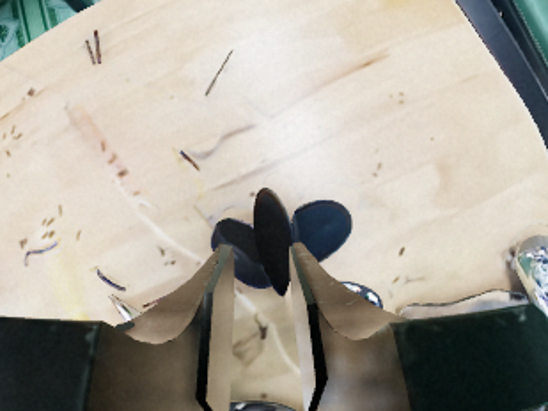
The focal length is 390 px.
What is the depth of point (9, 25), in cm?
75.1
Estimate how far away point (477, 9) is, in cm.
22.6
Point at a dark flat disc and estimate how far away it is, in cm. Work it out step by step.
Pixel: (325, 232)
Edge pixels: (299, 206), (340, 246)
Apparent span = √((340 - 299)² + (246 - 206)²) = 57 px
Physical span ≈ 3.2 cm
Distance = focal length · physical span / apparent span = 390 · 3.2 / 57 = 21.9 cm
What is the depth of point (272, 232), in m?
0.217
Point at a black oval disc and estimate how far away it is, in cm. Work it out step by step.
Pixel: (270, 231)
Edge pixels: (273, 191), (273, 288)
Apparent span = 288 - 191 = 97 px
Physical span ≈ 5.5 cm
Distance = focal length · physical span / apparent span = 390 · 5.5 / 97 = 22.1 cm
